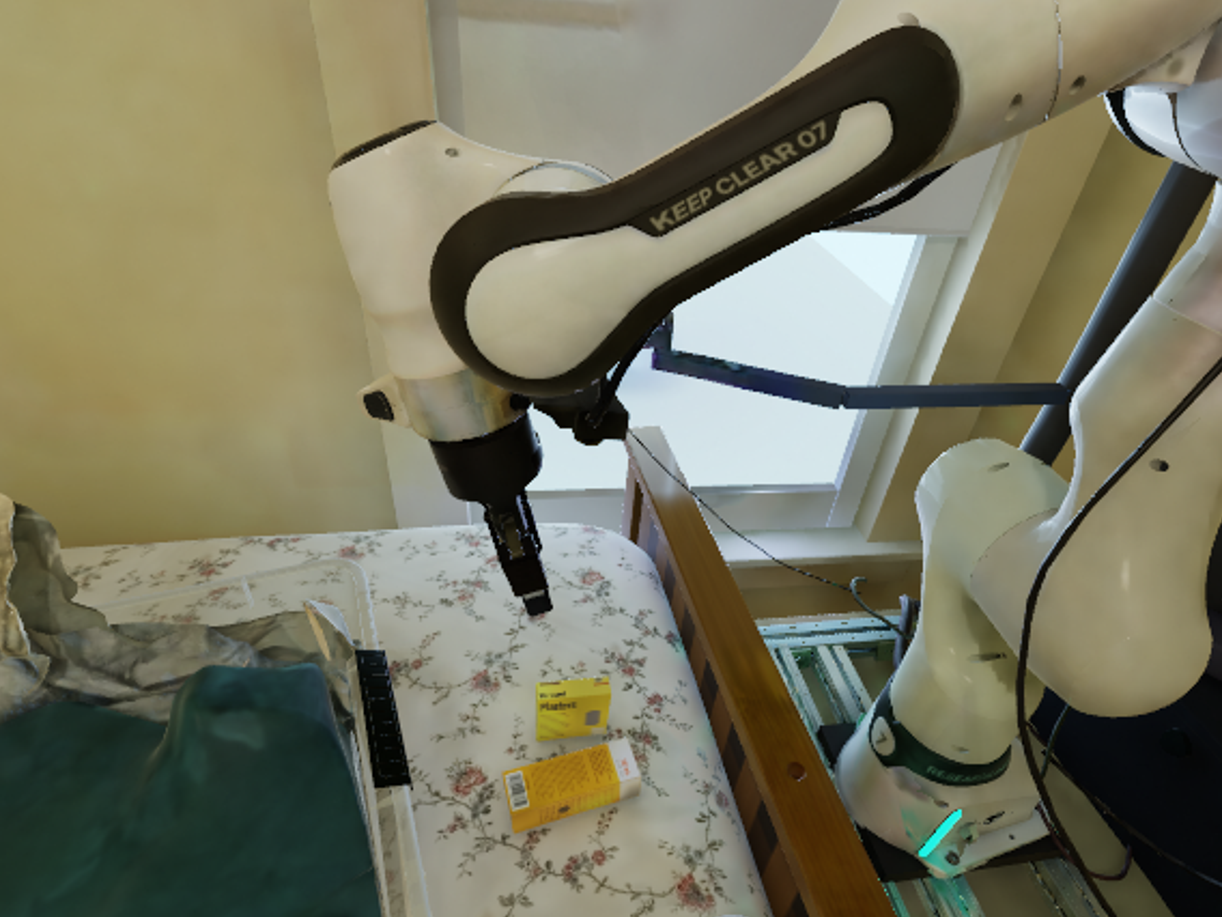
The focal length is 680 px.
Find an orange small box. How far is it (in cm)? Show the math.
Position in the image: (612, 760)
Edges: (508, 802), (636, 766)
Apparent span = sqrt((636 - 508)^2 + (802 - 766)^2) = 133 px
True span ≈ 13.6 cm
Distance = focal length * true span / apparent span = 680 * 13.6 / 133 = 69.5 cm
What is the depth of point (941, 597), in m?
0.580
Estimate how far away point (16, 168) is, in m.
0.897
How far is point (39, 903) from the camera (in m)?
0.436
